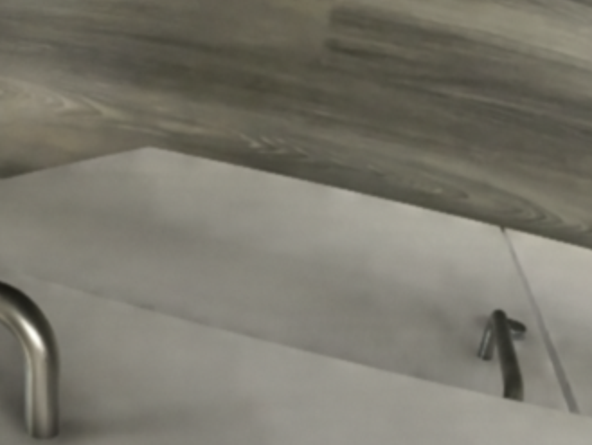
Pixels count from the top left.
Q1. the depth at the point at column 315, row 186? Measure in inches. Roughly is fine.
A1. 29

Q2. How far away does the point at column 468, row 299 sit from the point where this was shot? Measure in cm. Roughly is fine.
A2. 43

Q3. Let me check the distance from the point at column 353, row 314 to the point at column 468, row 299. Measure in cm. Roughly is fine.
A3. 10

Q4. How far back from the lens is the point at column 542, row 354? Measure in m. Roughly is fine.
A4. 0.35

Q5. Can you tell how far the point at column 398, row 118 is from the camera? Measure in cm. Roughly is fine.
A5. 83

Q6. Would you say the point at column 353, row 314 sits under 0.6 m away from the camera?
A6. Yes.

